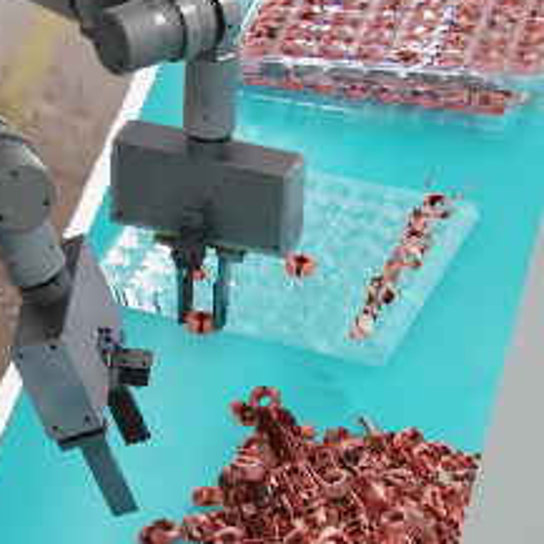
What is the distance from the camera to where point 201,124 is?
4.13 m

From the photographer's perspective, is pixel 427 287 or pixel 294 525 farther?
pixel 427 287

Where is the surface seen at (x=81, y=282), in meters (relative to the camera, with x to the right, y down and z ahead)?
(-0.148, 0.008, 3.747)

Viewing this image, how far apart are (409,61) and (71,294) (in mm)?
996

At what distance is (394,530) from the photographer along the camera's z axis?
3893mm

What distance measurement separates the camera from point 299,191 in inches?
163.93

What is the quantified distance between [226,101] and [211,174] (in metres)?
0.07

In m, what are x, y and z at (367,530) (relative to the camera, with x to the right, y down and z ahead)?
(0.077, 0.210, 3.920)

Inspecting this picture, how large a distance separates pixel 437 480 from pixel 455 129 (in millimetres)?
674

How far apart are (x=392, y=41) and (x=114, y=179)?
580mm

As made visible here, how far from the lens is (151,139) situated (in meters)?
4.17

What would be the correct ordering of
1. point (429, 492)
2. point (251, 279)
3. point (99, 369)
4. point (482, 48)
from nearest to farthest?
1. point (99, 369)
2. point (429, 492)
3. point (251, 279)
4. point (482, 48)

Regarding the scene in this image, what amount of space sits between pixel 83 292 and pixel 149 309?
55.1cm

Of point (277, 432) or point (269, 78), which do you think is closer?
point (277, 432)

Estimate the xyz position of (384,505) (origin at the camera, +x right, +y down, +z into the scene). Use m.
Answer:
(0.092, 0.190, 3.924)

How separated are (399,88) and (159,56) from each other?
62.3 cm

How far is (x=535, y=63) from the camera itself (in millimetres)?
4636

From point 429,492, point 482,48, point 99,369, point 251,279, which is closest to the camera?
point 99,369

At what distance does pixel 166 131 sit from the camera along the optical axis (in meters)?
4.19

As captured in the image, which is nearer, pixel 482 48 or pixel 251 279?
pixel 251 279

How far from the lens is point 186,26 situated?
4.04 m

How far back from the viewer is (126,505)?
3.76 meters

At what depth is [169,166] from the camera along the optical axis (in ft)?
13.66
